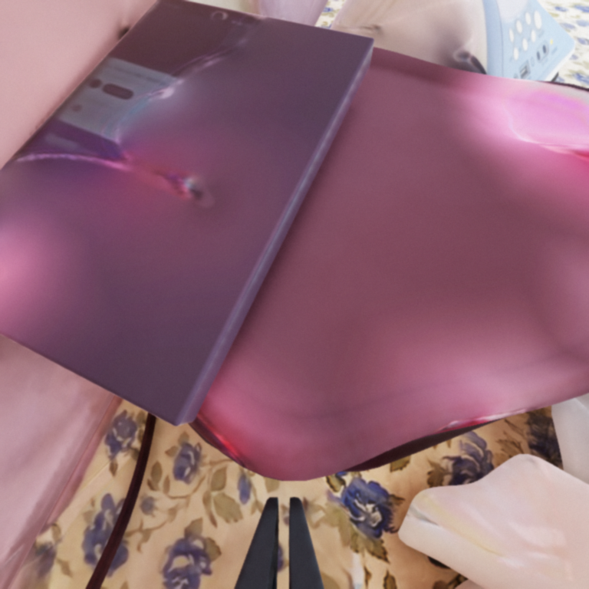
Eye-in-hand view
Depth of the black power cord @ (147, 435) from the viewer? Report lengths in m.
Around 0.153m

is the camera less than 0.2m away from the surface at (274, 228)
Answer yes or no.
Yes

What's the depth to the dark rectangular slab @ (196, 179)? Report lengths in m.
Around 0.099m

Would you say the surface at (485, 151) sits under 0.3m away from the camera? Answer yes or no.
Yes

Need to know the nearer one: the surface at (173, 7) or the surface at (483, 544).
The surface at (483, 544)

